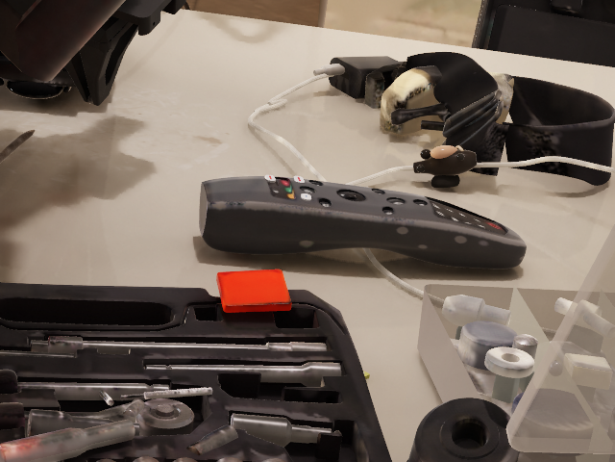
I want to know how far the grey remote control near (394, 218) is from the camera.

1.071 meters

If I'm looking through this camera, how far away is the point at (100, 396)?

0.857 meters

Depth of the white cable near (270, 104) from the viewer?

1.329 meters

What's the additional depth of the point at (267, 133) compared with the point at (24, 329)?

0.352 meters

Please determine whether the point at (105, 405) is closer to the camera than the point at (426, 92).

yes

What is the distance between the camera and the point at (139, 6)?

1.103 meters

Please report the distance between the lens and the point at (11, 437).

0.803 meters

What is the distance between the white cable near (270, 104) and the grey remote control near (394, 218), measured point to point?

0.281 meters

